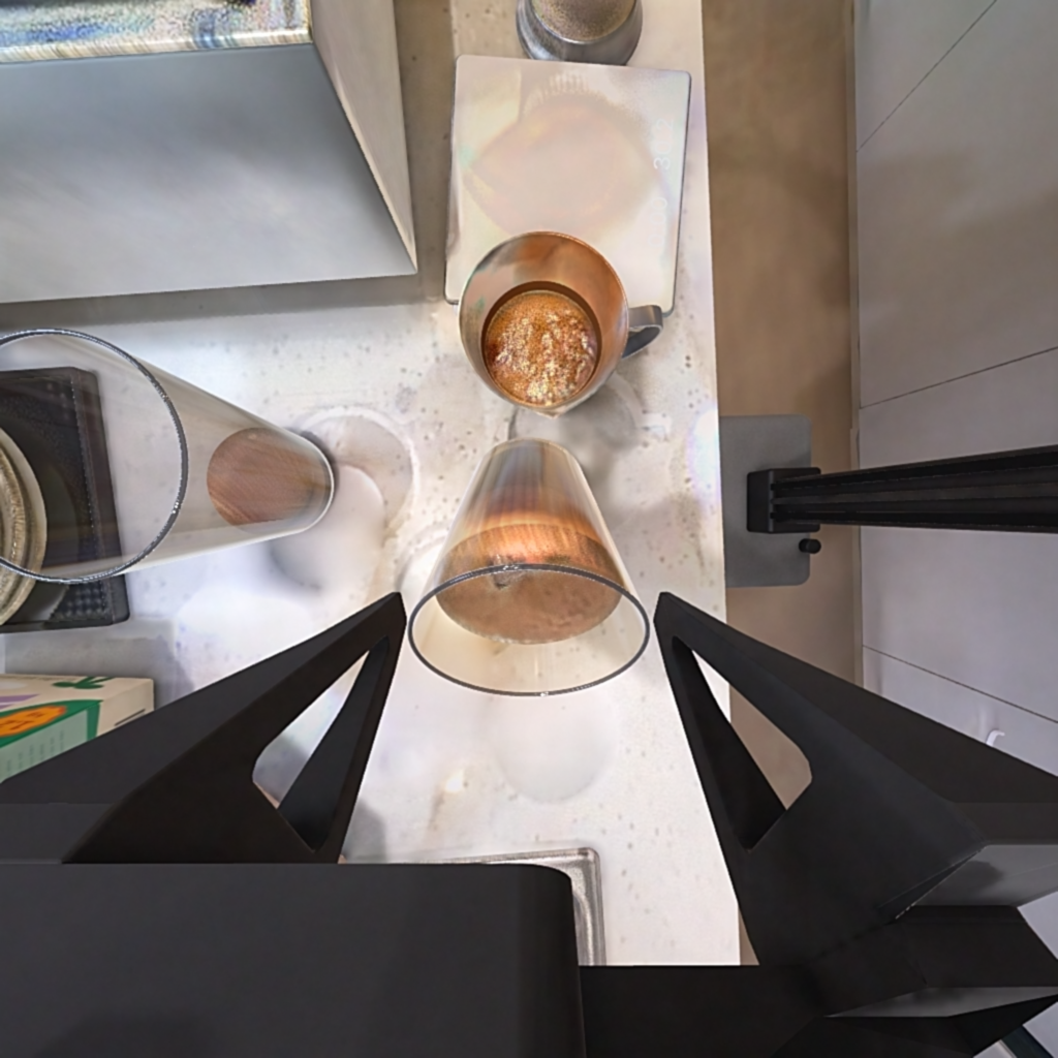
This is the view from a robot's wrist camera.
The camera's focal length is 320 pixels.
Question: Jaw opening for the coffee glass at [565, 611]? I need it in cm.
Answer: 7.2 cm.

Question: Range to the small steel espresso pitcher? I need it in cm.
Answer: 16.0 cm.

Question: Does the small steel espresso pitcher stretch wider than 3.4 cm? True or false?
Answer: True.

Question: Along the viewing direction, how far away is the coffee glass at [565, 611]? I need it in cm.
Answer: 12.8 cm.

